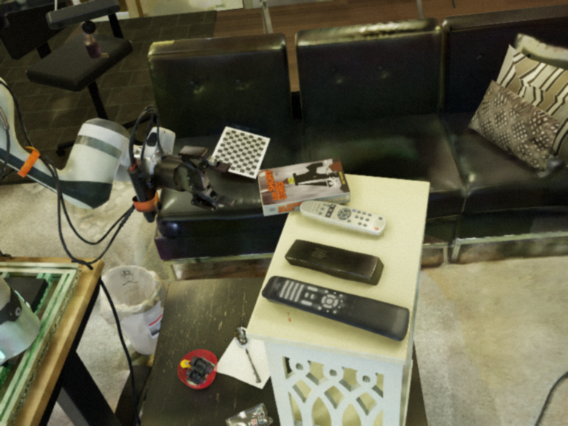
**Question:** I want to know how far the spot at pixel (200, 239) is from the camera. Give it in meters.
**Answer:** Roughly 2.38 m

**Question:** At what distance from the camera does the silver remote at (379, 224) appear (meters)?
**Answer:** Roughly 1.08 m

**Question:** The spot at pixel (478, 378) — depth (meters)?
**Answer:** Roughly 2.10 m

**Question:** What is the Euclidean distance between the dark rectangular block at (347, 266) and the black remote at (362, 312) (meters)?
**Answer:** Roughly 0.10 m

